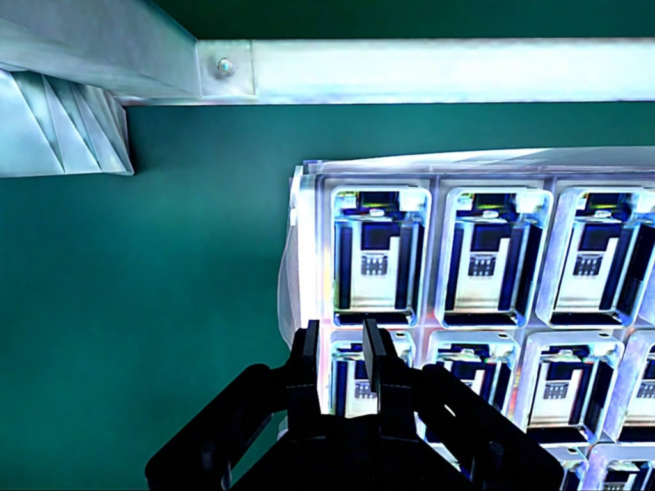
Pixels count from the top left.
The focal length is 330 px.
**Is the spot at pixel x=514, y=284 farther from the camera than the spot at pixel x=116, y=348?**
no

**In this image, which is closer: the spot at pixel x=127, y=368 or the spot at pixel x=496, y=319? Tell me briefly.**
It's the spot at pixel x=496, y=319.

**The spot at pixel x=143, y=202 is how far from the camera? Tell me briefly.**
Its depth is about 266 mm.

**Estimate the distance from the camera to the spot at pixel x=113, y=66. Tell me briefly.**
142 mm or so.

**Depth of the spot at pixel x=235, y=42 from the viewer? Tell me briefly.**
Looks like 230 mm.

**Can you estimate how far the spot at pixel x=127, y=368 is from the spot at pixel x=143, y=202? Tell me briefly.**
It comes to 165 mm.

